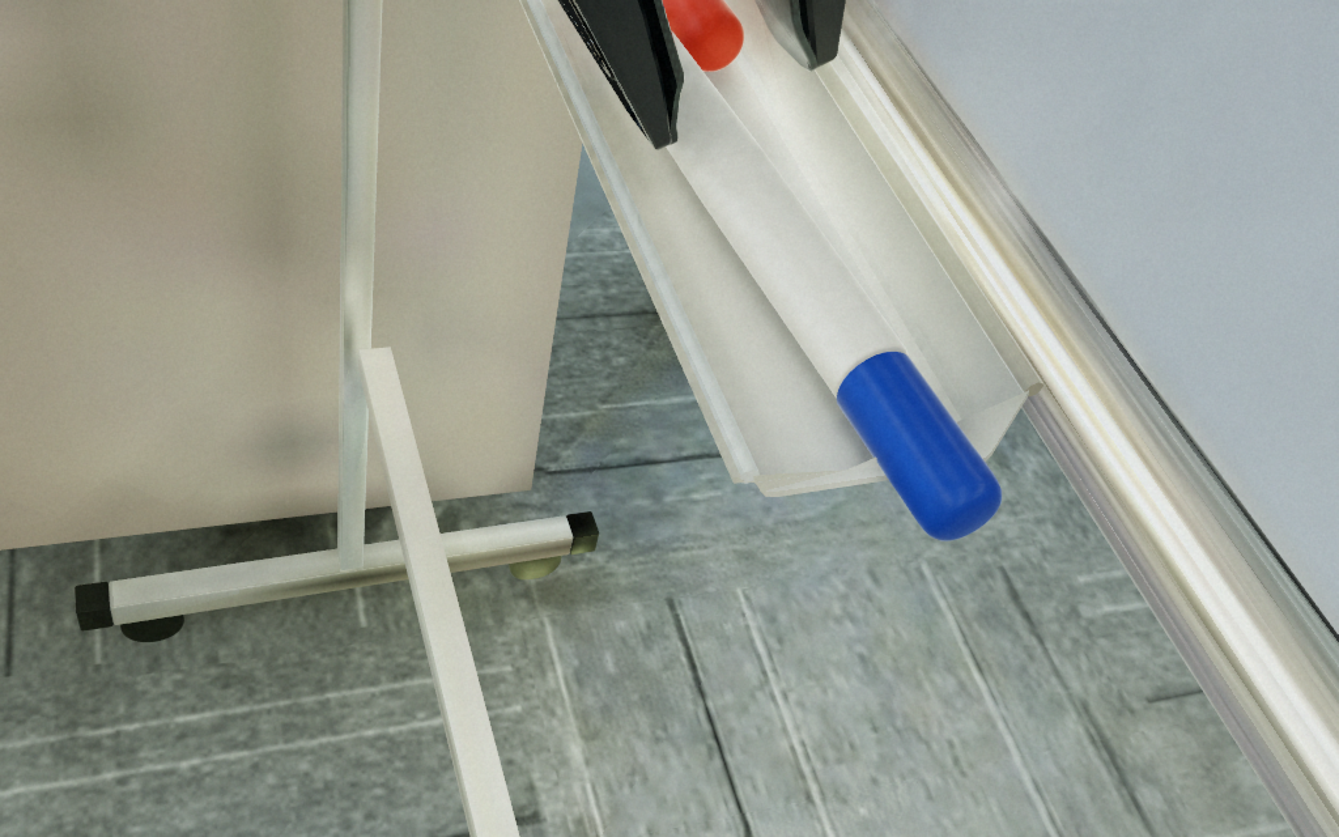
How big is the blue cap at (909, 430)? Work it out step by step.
Real span ≈ 2.4 cm
Edges: (863, 361), (976, 529)
Apparent span = √((976 − 863)² + (529 − 361)²) = 202 px
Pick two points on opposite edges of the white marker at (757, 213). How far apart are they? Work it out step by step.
Real span ≈ 1.1 cm
Edges: (725, 236), (792, 190)
Apparent span = √((792 − 725)² + (236 − 190)²) = 81 px
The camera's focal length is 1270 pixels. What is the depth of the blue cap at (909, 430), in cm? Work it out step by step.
Depth = focal length × real span / apparent span = 1270 × 2.4 / 202 = 15.1 cm
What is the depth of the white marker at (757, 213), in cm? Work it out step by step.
Depth = focal length × real span / apparent span = 1270 × 1.1 / 81 = 17.2 cm
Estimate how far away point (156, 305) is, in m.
0.831
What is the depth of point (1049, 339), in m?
0.156
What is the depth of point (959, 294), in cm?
16.5
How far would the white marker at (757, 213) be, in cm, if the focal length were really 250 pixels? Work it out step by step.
Depth = focal length × real span / apparent span = 250 × 1.1 / 81 = 3.4 cm
